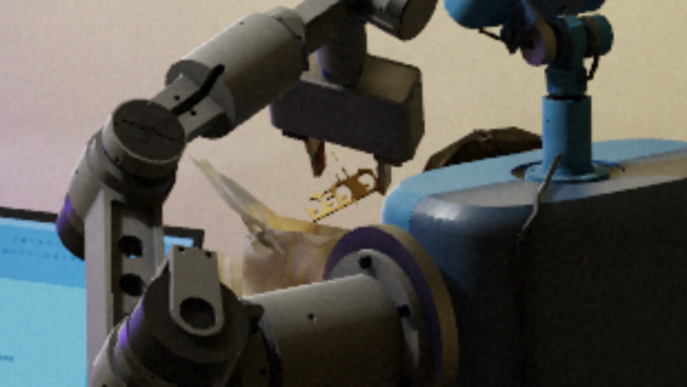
Which is at less depth: the surface at (x=552, y=365) or the surface at (x=267, y=219)?
Options: the surface at (x=267, y=219) | the surface at (x=552, y=365)
the surface at (x=552, y=365)
Measure the surface at (x=641, y=212) to the surface at (x=130, y=363), straight line.
Options: 1.5 ft | 2.8 ft | 5.4 ft
1.5 ft
Please give distance of the surface at (x=190, y=365) from the surface at (x=552, y=365).
Options: 1.1 ft | 0.7 ft
1.1 ft
What is the distance between the camera and the surface at (x=559, y=310)?
Options: 9.5 ft | 4.8 ft | 2.4 ft
9.5 ft
